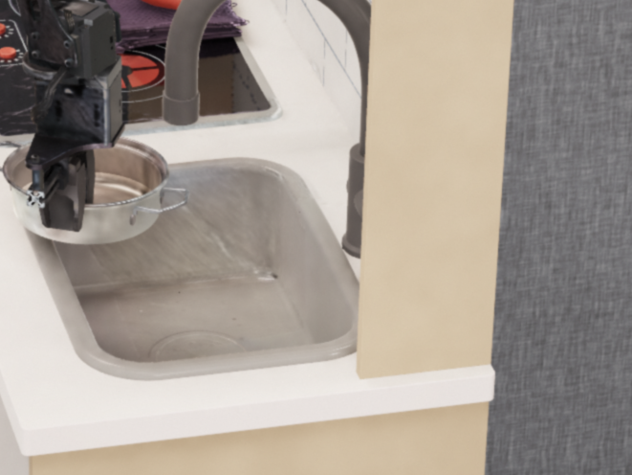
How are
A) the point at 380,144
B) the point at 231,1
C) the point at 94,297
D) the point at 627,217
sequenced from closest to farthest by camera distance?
the point at 380,144
the point at 94,297
the point at 231,1
the point at 627,217

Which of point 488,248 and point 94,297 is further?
point 94,297

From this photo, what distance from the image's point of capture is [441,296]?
2089 millimetres

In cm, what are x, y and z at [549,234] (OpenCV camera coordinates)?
(19.2, -0.3, 297.8)

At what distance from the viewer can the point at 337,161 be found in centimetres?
233.2

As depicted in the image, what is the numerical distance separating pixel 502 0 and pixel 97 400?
328 millimetres

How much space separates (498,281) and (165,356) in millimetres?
788

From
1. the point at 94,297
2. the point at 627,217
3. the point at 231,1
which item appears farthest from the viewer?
the point at 627,217

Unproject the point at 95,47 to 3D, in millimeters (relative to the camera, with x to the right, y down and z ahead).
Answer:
(-127, -109, 2080)

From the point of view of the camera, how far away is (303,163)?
2328mm

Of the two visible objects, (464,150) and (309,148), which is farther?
(309,148)

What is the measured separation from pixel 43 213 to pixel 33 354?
3.54 inches

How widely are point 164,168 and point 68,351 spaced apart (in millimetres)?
149

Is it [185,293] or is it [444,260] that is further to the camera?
[185,293]

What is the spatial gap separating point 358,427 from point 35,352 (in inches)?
7.62

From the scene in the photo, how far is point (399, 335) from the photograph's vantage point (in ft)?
6.872

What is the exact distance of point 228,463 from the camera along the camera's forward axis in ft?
6.910

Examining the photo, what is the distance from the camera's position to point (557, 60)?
114.09 inches

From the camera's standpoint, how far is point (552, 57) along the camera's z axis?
2.895 meters

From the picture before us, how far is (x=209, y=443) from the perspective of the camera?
209.6 cm

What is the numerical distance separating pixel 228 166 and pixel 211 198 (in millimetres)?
23

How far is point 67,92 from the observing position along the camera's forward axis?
210.5 centimetres

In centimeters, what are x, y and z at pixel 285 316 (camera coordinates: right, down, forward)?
(-1.9, 5.0, 228.6)
